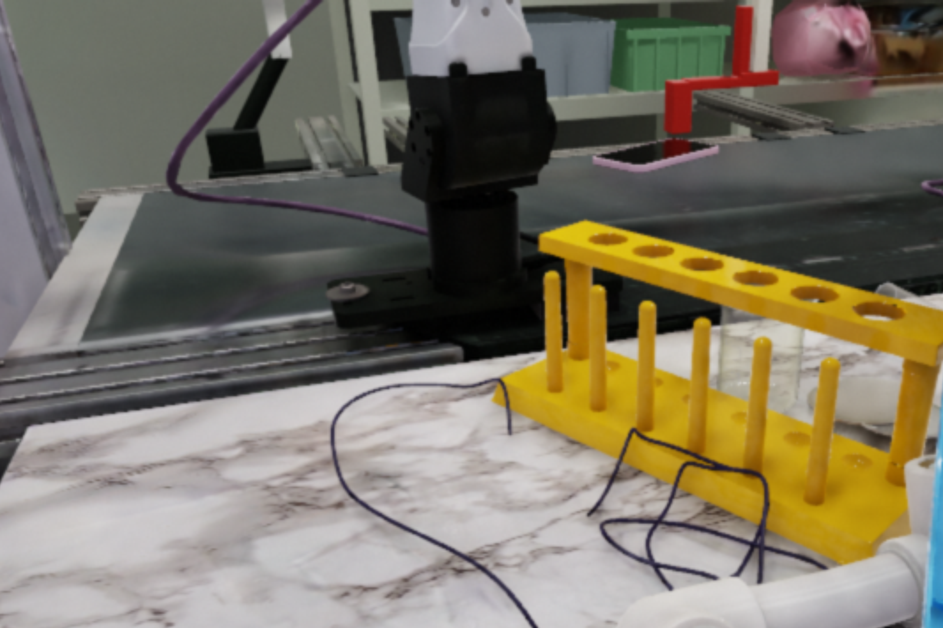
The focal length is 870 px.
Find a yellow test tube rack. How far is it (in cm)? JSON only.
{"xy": [862, 496], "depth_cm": 38.8}
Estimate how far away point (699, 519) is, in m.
0.399
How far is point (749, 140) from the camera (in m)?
1.200
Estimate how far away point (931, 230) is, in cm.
79.9
